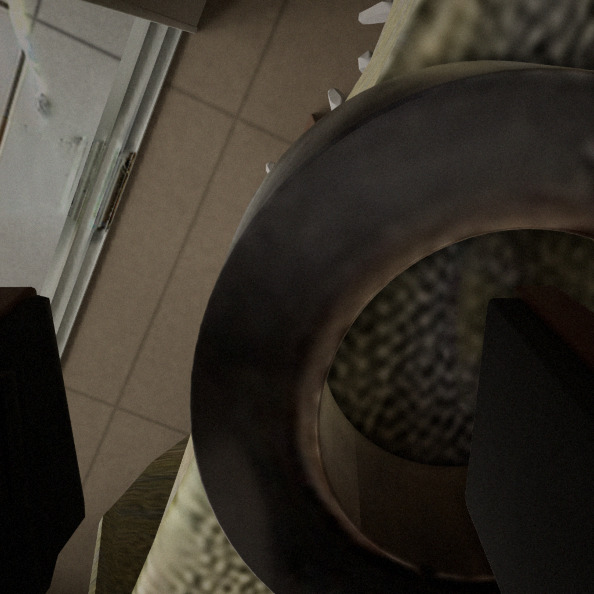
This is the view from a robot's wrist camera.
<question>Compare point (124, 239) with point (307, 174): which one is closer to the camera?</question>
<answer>point (307, 174)</answer>
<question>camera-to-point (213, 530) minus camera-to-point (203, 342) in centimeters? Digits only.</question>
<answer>3.6</answer>
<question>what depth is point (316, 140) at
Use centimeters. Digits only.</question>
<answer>6.2</answer>
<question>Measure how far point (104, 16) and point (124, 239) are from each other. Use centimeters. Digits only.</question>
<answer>30.2</answer>
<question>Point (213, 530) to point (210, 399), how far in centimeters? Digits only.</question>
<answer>4.2</answer>
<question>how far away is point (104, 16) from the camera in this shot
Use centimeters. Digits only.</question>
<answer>83.5</answer>
